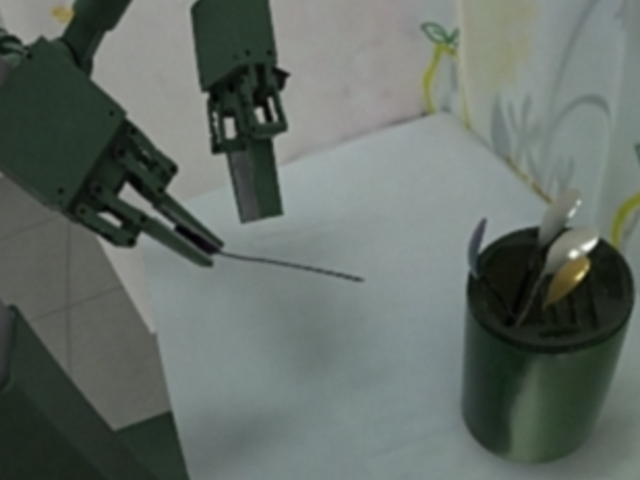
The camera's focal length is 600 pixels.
I want to know how far the point at (46, 456) is from the camera. [inches] Round it.
27 inches
does the camera sit more than 90 inches from the point at (170, 470)
Reply YES or NO.
NO
How far is the point at (170, 470) located from the point at (591, 272) (inches)? Round it.
37 inches
Check: the point at (214, 141) nearer than 34 inches to camera? Reply YES or NO.
YES
Depth estimate for the point at (591, 272), please. [inches] Round it.
19 inches
Where along the depth axis is the point at (576, 433), counting from the camera (inches)? Round it.
20 inches
I want to know how far the point at (475, 253) is from the camera. [inches] Round it.
18 inches
